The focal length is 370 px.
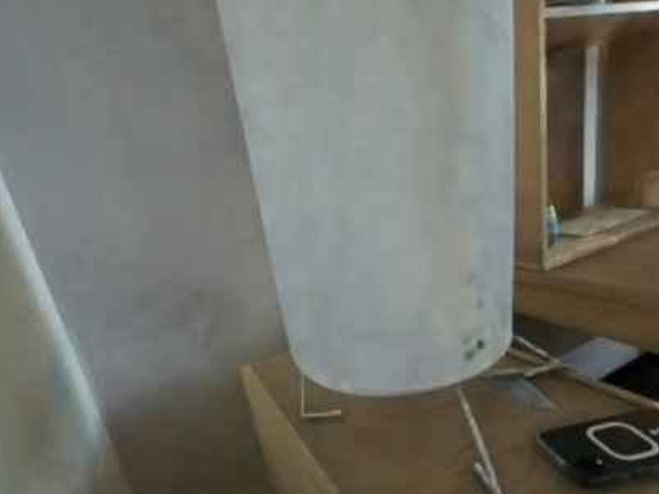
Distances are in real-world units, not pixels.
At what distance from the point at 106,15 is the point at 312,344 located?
2.187 ft

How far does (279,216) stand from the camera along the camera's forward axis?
0.39 meters

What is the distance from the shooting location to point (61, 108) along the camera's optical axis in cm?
62.5

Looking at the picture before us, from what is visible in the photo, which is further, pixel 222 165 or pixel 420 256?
pixel 222 165

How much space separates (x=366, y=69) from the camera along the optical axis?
31.8 cm

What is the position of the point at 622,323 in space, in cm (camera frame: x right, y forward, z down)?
(52.5, 71.0, 15.0)

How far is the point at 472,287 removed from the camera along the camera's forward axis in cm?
36.7

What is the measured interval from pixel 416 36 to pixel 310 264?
0.21 meters

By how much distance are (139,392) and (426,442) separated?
590 millimetres

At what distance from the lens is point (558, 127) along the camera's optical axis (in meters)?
1.14

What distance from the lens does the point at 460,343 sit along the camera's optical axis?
372 mm

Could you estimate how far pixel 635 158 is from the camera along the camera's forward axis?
1.17m

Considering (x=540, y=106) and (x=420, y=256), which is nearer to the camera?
(x=420, y=256)

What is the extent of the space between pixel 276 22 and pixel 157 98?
1.521 ft

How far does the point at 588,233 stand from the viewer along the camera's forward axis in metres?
0.95

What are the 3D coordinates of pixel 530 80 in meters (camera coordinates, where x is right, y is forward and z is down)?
(0.363, 0.758, -0.296)

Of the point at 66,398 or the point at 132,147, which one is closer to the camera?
the point at 66,398
